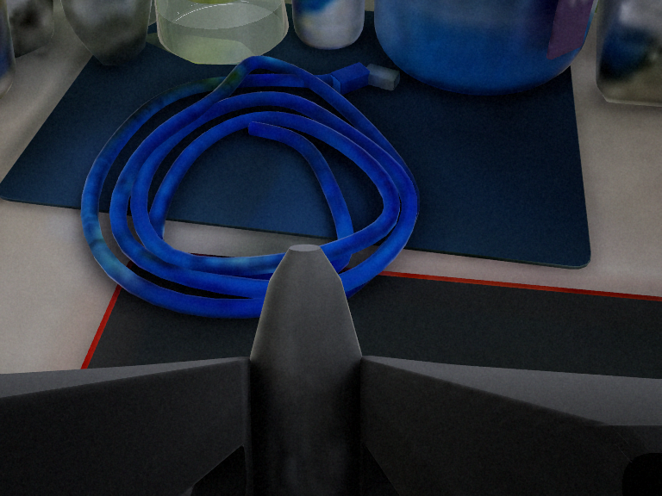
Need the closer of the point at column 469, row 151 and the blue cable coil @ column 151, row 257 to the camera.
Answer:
the blue cable coil @ column 151, row 257
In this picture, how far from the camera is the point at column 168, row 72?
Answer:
39 cm
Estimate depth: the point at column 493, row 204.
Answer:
31 cm
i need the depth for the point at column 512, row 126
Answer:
35 cm
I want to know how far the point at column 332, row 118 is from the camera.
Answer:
34 cm
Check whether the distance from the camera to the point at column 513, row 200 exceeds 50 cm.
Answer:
no
